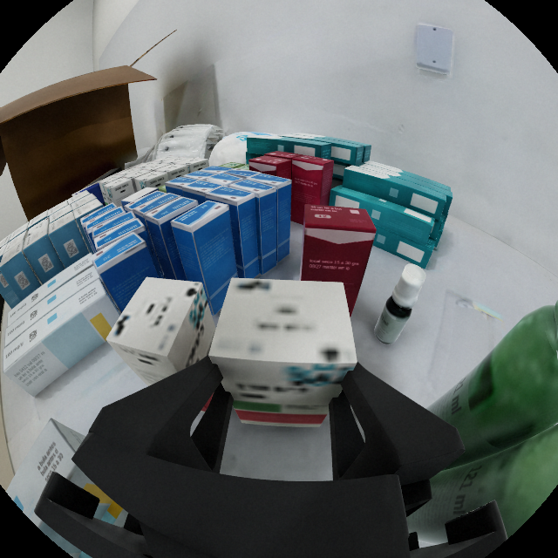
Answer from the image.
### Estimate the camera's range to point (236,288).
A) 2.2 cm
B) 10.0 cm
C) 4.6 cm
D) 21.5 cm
B

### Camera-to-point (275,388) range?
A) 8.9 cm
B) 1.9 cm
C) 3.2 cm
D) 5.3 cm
A

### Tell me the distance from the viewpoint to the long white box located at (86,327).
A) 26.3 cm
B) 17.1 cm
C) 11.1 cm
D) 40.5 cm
B

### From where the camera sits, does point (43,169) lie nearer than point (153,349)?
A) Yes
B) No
B

